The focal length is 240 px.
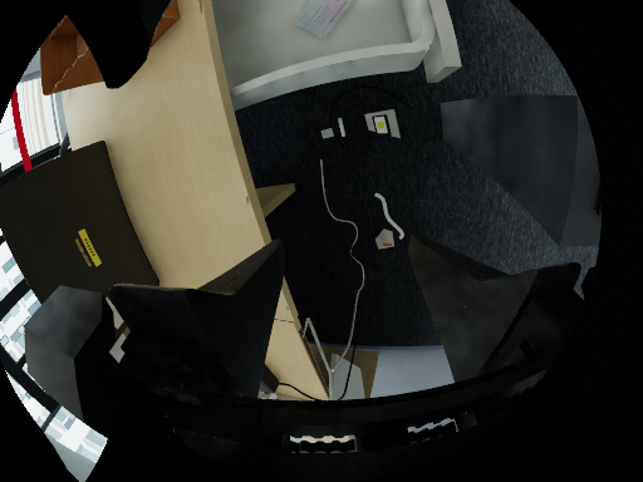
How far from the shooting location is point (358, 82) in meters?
0.714

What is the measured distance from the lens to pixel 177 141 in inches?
9.13

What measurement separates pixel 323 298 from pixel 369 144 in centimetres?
87.9

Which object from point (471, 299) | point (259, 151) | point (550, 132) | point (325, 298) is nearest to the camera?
point (471, 299)

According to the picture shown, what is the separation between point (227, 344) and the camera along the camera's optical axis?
5.6cm

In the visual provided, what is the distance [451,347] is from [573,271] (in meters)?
0.053

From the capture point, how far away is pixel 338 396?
1.858 feet

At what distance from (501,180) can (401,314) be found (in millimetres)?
1087

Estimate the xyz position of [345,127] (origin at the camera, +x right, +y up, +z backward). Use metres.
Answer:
(0.093, 0.432, -0.822)

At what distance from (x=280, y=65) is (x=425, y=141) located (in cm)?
66.6

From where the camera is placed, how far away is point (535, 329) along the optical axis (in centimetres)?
4.0

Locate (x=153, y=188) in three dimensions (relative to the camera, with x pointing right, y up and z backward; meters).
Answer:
(-0.254, 0.079, -0.289)

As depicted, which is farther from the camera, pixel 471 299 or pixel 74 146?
pixel 74 146

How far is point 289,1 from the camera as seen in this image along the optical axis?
0.684ft

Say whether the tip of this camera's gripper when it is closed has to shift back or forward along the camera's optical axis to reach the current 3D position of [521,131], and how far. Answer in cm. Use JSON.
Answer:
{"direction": "forward", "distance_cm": 7.6}

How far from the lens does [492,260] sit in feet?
2.931

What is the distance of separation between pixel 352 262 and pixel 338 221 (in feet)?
0.754

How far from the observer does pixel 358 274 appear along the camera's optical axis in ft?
3.840

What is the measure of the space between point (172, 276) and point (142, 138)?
269 millimetres

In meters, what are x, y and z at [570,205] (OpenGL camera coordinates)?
(0.222, 0.032, -0.123)

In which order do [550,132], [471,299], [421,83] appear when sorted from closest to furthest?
1. [471,299]
2. [550,132]
3. [421,83]

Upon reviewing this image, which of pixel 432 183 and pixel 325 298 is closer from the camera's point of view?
pixel 432 183

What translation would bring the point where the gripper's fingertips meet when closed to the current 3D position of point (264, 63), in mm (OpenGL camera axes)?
(-98, 266, -157)

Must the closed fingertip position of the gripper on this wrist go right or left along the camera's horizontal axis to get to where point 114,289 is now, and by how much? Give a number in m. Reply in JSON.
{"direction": "left", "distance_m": 0.063}

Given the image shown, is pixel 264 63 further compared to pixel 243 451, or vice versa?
pixel 264 63

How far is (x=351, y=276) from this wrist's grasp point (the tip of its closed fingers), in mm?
1102

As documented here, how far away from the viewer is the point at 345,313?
1.353m
